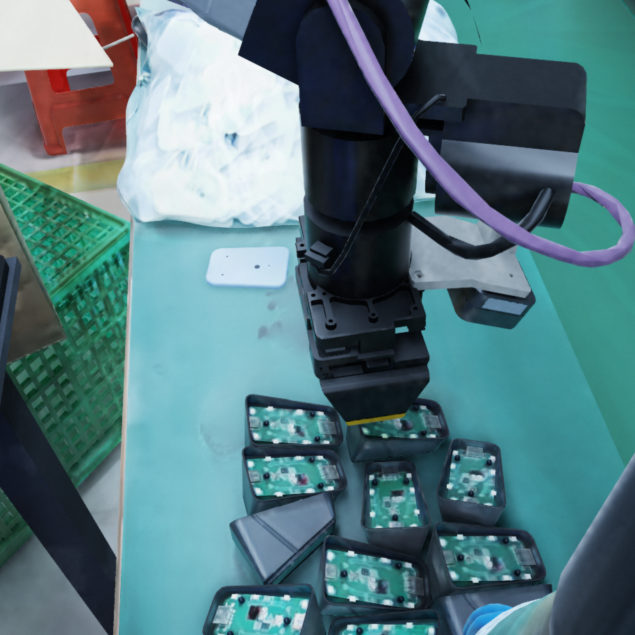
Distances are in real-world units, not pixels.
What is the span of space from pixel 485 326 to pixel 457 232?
198 mm

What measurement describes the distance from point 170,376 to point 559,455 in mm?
296

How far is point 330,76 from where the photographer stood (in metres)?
0.314

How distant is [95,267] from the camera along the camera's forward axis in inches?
48.16

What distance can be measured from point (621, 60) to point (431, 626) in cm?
69.4

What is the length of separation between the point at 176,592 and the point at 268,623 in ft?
0.252

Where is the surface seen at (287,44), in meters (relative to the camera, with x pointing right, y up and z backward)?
(-0.012, 0.109, -0.315)

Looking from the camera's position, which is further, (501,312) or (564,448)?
(564,448)

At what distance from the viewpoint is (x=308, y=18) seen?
298 mm

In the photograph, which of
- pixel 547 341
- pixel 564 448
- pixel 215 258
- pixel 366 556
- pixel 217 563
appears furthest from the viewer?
pixel 215 258

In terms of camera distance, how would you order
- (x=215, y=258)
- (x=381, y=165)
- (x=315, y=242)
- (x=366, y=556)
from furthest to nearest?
(x=215, y=258), (x=366, y=556), (x=315, y=242), (x=381, y=165)

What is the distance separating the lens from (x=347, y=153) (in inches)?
13.94

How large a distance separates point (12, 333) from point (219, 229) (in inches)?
18.29

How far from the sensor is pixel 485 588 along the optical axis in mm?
466

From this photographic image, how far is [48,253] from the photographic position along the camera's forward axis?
1.496 metres

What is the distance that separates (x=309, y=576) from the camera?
0.507 metres

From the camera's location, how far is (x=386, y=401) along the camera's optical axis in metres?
0.447

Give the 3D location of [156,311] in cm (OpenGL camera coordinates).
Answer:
(-13.6, 0.5, -66.9)

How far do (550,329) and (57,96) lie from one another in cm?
165.5

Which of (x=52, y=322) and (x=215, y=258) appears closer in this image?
(x=215, y=258)

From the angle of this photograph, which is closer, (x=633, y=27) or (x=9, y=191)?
(x=633, y=27)

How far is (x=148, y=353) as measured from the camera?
0.639 m

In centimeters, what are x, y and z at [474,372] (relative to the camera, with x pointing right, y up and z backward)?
(12.0, -4.2, -60.5)
